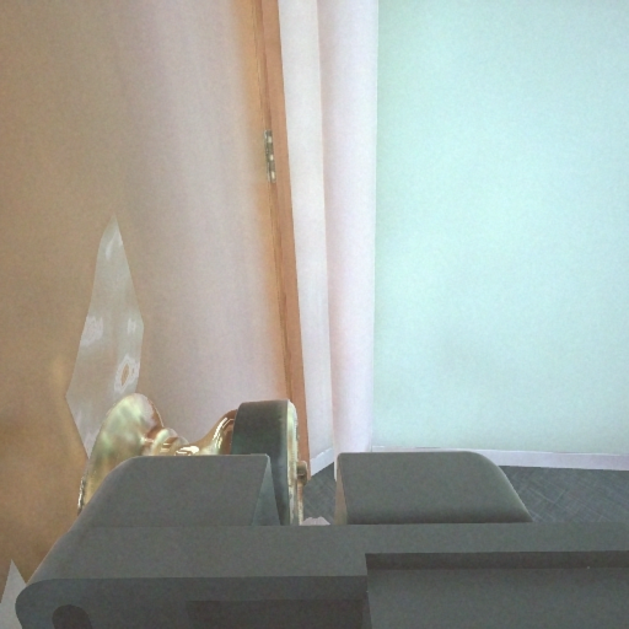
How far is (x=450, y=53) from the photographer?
2.852ft

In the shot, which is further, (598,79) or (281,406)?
(598,79)

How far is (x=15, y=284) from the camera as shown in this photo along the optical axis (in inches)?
3.62

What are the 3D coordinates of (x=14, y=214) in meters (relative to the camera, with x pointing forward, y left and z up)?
(0.093, 0.073, 0.024)

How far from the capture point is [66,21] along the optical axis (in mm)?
121

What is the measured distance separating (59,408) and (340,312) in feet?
2.99

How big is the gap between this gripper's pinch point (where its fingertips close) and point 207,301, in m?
0.17

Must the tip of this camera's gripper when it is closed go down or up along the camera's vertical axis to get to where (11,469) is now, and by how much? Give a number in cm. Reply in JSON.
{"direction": "up", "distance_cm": 4.5}

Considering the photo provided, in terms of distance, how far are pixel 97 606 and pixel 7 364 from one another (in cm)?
7.6

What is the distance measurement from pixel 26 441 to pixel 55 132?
86 millimetres

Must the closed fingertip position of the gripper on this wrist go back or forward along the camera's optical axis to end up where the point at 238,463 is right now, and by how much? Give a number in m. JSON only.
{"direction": "back", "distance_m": 0.099}

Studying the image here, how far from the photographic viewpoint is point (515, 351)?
3.769 feet

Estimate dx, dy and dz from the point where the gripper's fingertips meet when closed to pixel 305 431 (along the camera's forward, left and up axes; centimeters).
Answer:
(107.1, 2.9, -29.2)

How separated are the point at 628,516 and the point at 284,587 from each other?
5.040ft

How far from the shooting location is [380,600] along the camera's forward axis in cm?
3.2

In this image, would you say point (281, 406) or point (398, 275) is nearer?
point (281, 406)

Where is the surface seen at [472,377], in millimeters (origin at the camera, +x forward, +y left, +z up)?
(1198, -495, -198)

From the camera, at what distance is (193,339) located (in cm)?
23.3

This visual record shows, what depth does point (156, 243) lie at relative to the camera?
0.18 m

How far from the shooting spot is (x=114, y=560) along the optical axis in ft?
0.11

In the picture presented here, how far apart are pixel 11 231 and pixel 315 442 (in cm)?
128.2

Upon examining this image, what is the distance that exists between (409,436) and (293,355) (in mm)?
539

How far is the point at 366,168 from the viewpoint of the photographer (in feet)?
2.84

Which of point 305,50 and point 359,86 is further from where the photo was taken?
point 305,50

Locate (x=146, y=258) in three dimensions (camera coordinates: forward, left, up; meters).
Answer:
(0.171, 0.075, 0.025)

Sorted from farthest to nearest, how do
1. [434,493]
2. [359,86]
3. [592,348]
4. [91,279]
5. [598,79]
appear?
[592,348] → [598,79] → [359,86] → [91,279] → [434,493]

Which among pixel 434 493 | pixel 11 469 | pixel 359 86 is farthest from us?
pixel 359 86
